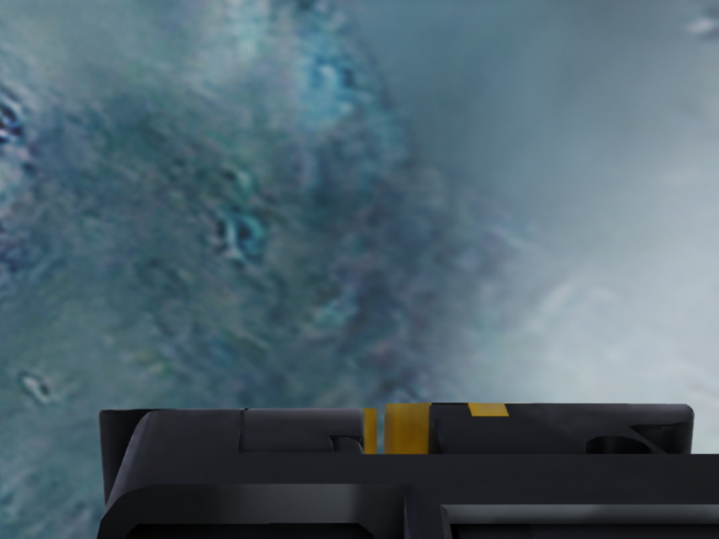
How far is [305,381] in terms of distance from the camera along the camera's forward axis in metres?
0.194

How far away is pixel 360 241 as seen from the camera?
7.45 inches

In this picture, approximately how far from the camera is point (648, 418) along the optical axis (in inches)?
3.84

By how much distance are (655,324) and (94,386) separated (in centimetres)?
10.5

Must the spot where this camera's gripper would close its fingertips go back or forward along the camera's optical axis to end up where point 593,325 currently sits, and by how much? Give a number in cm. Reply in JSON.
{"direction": "forward", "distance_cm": 2.7}

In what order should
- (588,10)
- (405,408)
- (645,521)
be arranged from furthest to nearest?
(588,10) → (405,408) → (645,521)

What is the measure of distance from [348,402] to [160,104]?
0.065 meters

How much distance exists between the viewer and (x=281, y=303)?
192mm

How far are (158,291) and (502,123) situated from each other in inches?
2.78

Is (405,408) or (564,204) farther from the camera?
(564,204)

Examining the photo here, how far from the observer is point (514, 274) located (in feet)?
0.619

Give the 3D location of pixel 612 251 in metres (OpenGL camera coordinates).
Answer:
(0.046, 0.003, -0.187)

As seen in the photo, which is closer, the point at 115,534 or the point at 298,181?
the point at 115,534

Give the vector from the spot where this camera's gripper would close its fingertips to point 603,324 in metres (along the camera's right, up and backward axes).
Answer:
(0.041, 0.019, -0.026)

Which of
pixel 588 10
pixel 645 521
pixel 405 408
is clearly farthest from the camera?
pixel 588 10

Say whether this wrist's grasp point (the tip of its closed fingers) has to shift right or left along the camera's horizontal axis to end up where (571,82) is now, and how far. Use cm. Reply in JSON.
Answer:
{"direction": "right", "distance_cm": 3.4}

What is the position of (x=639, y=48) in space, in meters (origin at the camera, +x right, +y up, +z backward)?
(0.049, 0.039, -0.181)

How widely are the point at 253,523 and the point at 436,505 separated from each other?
1.4cm

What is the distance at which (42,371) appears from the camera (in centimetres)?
19.7

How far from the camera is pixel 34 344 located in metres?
0.196

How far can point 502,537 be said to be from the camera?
7.0 centimetres

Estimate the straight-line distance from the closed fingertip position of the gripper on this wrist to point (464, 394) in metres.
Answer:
0.034

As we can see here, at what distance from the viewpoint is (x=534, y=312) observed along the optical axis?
190mm

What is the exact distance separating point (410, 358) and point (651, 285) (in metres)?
0.046

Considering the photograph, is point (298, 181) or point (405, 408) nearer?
point (405, 408)

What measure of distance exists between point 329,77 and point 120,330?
2.42 inches

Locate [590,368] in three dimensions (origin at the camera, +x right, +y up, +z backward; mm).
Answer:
(43, -18, -191)
